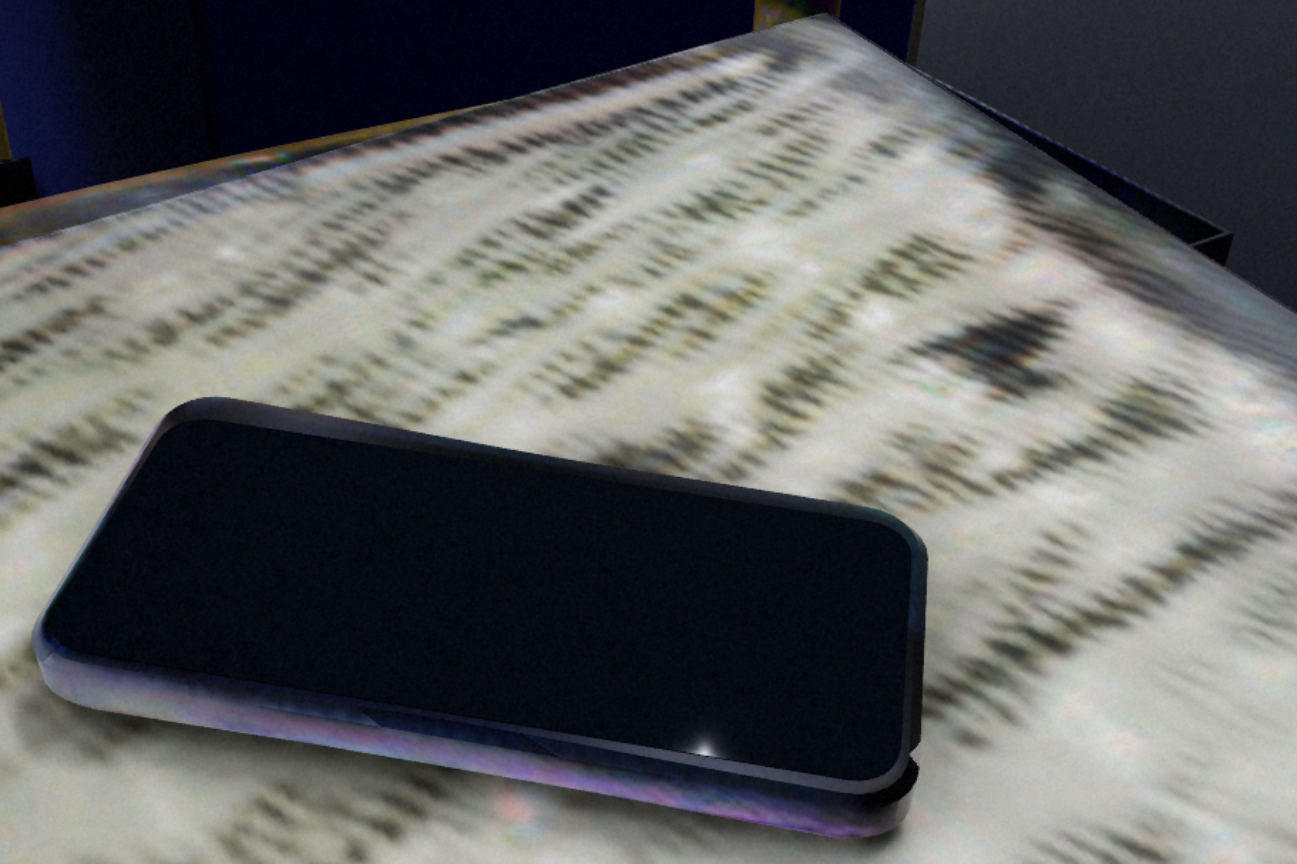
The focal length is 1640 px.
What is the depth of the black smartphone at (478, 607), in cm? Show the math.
Physical size ≈ 14.0 cm
Opposite edges: (85, 539), (922, 684)
Apparent size = √((922 - 85)² + (684 - 539)²) = 849 px
Distance from the camera = focal length · physical size / apparent size = 1640 · 14.0 / 849 = 27.0 cm
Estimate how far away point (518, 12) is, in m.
0.597
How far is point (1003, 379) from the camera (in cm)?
35.0
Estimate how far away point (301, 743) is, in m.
0.262
